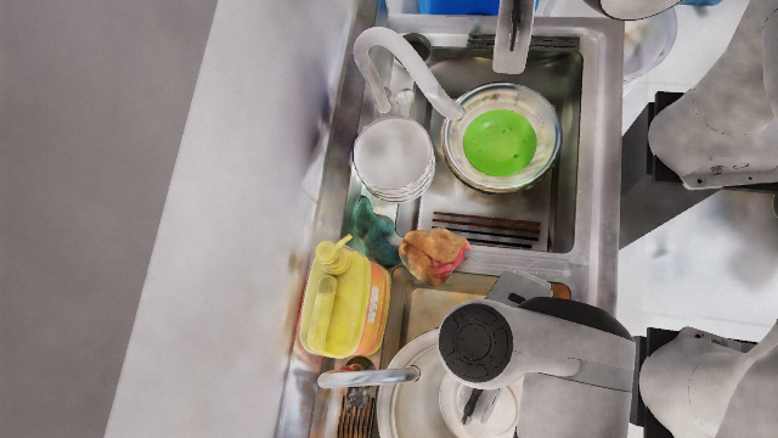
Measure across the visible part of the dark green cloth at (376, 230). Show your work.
Real span ≈ 12.9 cm
Opposite edges: (357, 205), (400, 262)
Span in the image = sqrt((400 - 357)^2 + (262 - 205)^2) = 71 px
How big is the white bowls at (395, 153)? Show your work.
Real span ≈ 13.4 cm
Opposite edges: (352, 153), (432, 153)
Span in the image = 432 - 352 = 80 px
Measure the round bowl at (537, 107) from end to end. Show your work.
Real span ≈ 23.2 cm
Opposite edges: (444, 135), (560, 135)
Span in the image = 560 - 444 = 116 px
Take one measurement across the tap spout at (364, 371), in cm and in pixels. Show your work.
Real span ≈ 13.6 cm
Opposite edges: (324, 373), (420, 369)
Span in the image = sqrt((420 - 324)^2 + (373 - 369)^2) = 96 px
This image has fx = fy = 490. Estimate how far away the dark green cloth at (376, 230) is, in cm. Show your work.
Depth = focal length * real span / span in the image = 490 * 12.9 / 71 = 89.0 cm
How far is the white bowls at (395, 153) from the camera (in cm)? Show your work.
Depth = focal length * real span / span in the image = 490 * 13.4 / 80 = 82.1 cm
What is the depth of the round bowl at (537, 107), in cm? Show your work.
Depth = focal length * real span / span in the image = 490 * 23.2 / 116 = 98.0 cm
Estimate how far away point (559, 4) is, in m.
1.446
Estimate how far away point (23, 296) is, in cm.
30.0
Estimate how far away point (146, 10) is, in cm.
37.6
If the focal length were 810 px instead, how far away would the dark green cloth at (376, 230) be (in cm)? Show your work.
Depth = focal length * real span / span in the image = 810 * 12.9 / 71 = 147.2 cm
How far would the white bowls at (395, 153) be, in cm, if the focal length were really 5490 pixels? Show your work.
Depth = focal length * real span / span in the image = 5490 * 13.4 / 80 = 919.6 cm
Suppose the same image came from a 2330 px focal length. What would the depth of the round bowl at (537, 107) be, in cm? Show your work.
Depth = focal length * real span / span in the image = 2330 * 23.2 / 116 = 466.0 cm
